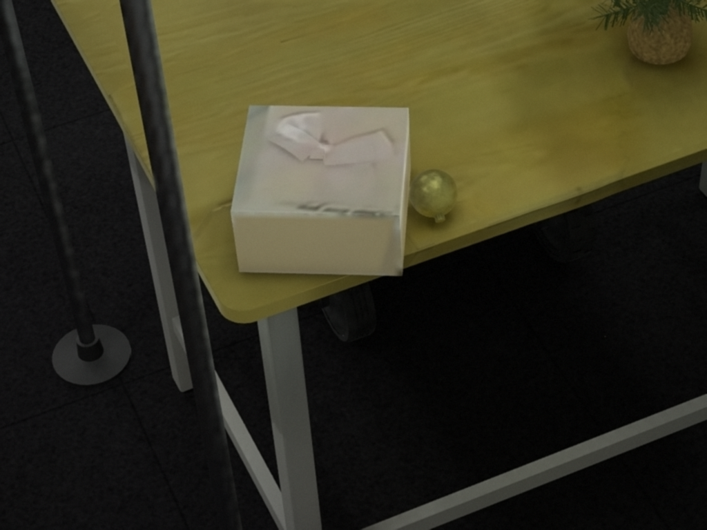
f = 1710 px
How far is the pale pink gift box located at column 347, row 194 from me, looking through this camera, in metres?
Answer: 1.65 metres
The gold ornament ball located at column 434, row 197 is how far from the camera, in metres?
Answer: 1.71 metres
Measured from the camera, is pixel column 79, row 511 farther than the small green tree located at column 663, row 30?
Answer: yes
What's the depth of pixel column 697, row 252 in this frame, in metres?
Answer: 2.70 metres
